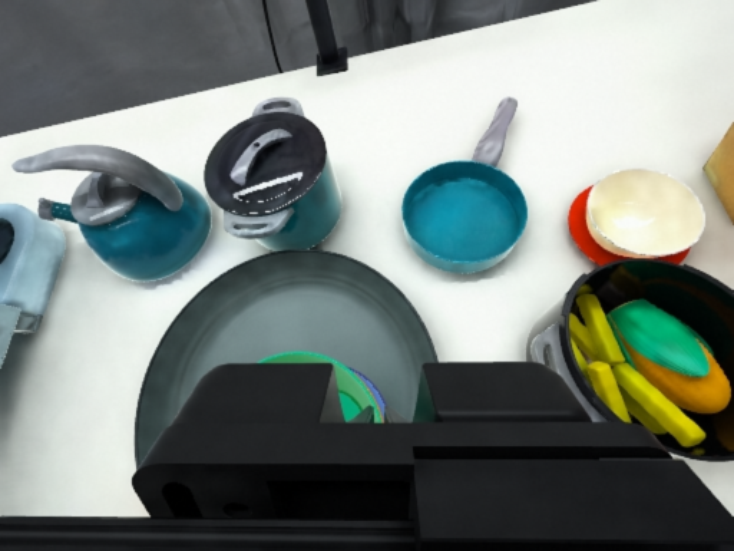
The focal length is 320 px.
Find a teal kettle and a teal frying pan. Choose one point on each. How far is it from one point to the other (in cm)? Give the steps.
Teal kettle: at (145, 247), depth ≈ 31.2 cm
Teal frying pan: at (458, 201), depth ≈ 33.3 cm
Offset in the image plane ≈ 31.2 cm
Depth offset = 33.3 - 31.2 = 2.1 cm
Total distance = √(offset in the image plane² + depth offset²) = √(31.2² + 2.1²) = 31.3 cm
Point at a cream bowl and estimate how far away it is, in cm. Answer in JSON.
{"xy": [661, 221], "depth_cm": 28.3}
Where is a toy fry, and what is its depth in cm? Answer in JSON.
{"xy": [685, 426], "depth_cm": 18.4}
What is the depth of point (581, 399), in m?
0.183
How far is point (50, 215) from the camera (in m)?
0.327
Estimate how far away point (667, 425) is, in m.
0.192
